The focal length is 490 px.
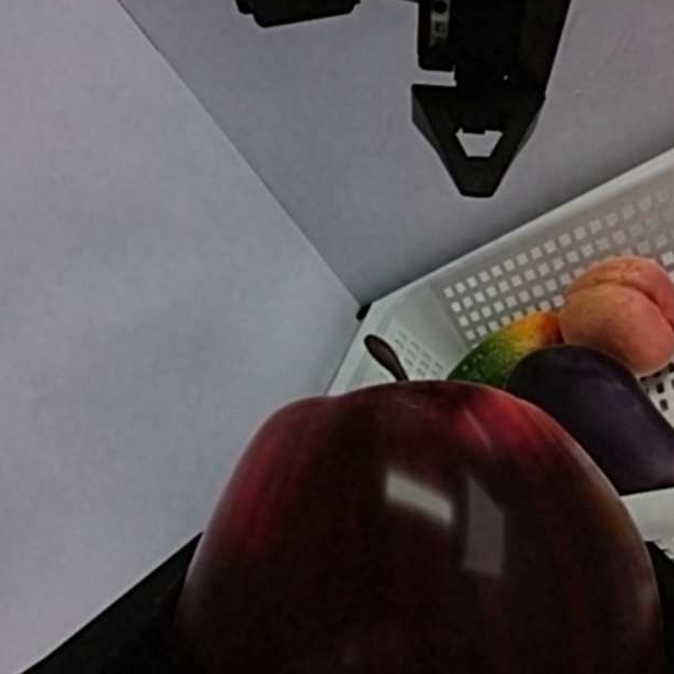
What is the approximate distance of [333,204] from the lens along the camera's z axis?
77.0cm

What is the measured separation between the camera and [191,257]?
616 millimetres

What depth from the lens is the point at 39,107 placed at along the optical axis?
1.799 ft

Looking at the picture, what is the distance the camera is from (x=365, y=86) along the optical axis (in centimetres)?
65.8

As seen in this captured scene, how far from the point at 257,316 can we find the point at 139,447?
23.3 cm

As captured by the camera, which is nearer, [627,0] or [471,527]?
[471,527]

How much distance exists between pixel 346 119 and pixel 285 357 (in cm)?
34.2

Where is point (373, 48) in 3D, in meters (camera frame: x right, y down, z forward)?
(0.051, -0.371, 0.629)

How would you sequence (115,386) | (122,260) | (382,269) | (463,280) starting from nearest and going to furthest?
(463,280) < (115,386) < (122,260) < (382,269)

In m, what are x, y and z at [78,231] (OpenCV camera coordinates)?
(-0.242, -0.102, 0.523)

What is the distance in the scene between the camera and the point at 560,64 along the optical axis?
0.57 m

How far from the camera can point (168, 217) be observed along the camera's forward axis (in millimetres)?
615

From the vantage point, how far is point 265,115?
28.55 inches

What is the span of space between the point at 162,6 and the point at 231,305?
407 mm

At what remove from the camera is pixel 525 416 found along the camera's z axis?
6.3cm

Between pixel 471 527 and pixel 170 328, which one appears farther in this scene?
pixel 170 328

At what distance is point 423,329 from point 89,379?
296mm

